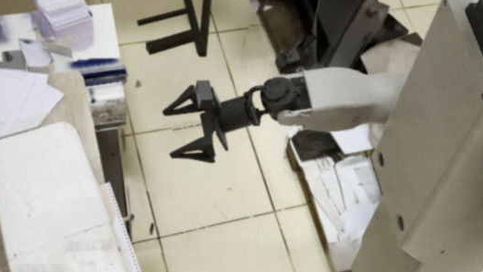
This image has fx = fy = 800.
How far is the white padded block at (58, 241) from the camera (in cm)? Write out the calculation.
Real span ~ 19.5 cm
Endpoints: (6, 259), (111, 223)
Apparent span = sqrt((111 - 6)**2 + (259 - 223)**2) = 111 px
Distance from the camera = focal length * real span / apparent span = 800 * 19.5 / 111 = 140.5 cm
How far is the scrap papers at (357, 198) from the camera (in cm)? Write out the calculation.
Real span ~ 16.0 cm
Endpoints: (333, 210), (377, 189)
Apparent span = sqrt((377 - 333)**2 + (210 - 189)**2) = 49 px
Distance from the camera = focal length * real span / apparent span = 800 * 16.0 / 49 = 261.2 cm
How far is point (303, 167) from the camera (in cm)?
268.2
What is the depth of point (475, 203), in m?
1.198
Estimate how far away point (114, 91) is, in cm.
203.6
